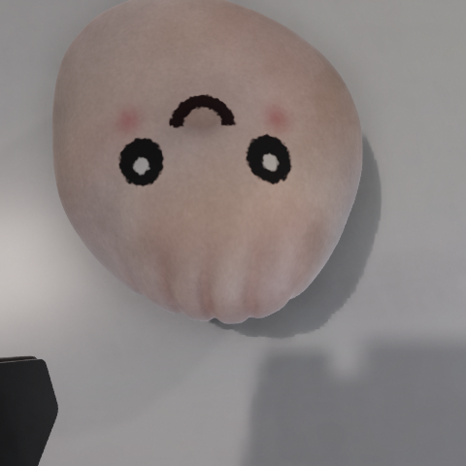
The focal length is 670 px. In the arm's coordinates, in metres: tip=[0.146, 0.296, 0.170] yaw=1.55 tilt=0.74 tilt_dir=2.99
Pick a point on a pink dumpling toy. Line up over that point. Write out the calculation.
Pink dumpling toy: at (216, 213)
Where the gripper would land: (250, 355)
Offset right in the image ≈ -0.012 m
Offset up in the image ≈ 0.036 m
Image right, in the arm's axes = (cos(yaw), sin(yaw)) = (cos(1.55), sin(1.55)) = (0.021, 1.000)
Image up, in the arm's axes = (-sin(yaw), cos(yaw)) = (-1.000, 0.021)
Move = offset right × image right + offset up × image up = -0.012 × (0.021, 1.000) + 0.036 × (-1.000, 0.021) = (-0.036, -0.011) m
Goal = tip + move = (0.146, 0.296) + (-0.036, -0.011) = (0.110, 0.285) m
Distance to move = √((-0.036)² + (-0.011)²) = 0.038 m
Lined up to begin with (within 0.02 m)? 0.038 ≥ 0.02, so no
